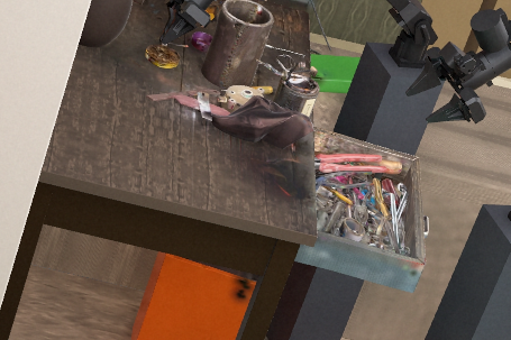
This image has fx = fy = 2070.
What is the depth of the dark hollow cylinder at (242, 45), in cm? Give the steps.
Physical size ~ 10.7 cm
Endpoints: (213, 36), (262, 52)
Size in the image = sqrt((262 - 213)**2 + (52 - 36)**2) = 52 px
Distance = focal length * physical size / size in the image = 2070 * 10.7 / 52 = 425.9 cm
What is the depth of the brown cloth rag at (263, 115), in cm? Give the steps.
Physical size ~ 8.9 cm
Endpoints: (255, 142), (269, 99)
Size in the image = sqrt((269 - 255)**2 + (142 - 99)**2) = 45 px
Distance = focal length * physical size / size in the image = 2070 * 8.9 / 45 = 409.4 cm
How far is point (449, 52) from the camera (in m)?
3.829
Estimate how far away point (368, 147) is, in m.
4.349
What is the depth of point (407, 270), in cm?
403.5
